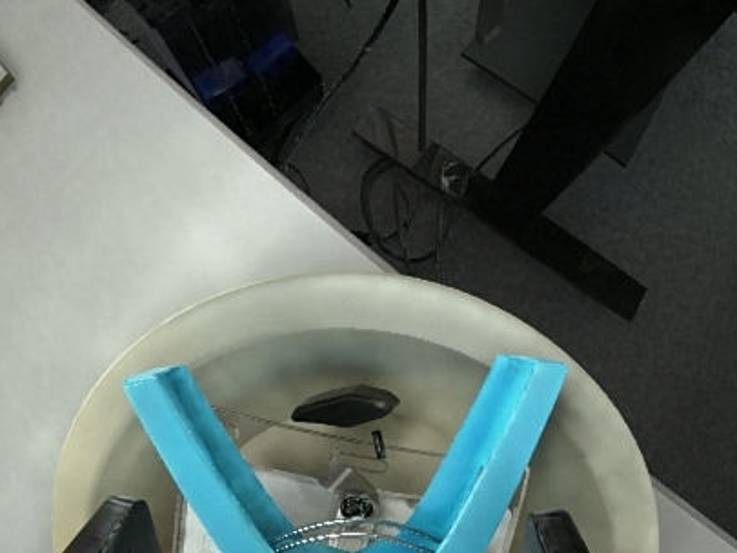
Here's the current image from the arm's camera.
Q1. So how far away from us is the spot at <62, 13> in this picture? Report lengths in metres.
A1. About 0.18 m.

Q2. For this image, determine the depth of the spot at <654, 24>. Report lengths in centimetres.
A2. About 30 cm.

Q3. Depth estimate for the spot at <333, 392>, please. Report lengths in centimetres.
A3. About 12 cm.

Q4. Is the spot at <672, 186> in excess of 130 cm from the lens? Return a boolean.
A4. False

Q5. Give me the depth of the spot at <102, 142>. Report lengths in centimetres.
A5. About 16 cm.

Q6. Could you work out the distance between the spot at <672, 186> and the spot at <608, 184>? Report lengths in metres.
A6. About 0.16 m.

